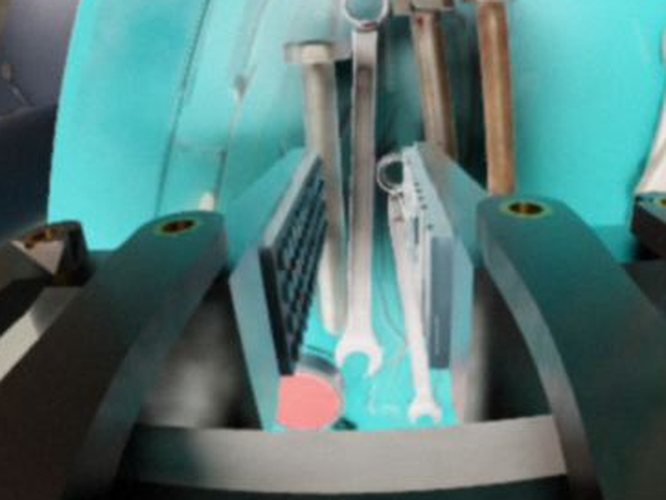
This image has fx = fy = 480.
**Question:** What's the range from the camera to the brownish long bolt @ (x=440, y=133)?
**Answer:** 5.2 in.

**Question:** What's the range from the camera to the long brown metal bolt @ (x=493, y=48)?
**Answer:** 4.7 in.

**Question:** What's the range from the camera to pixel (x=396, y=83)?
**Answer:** 5.4 in.

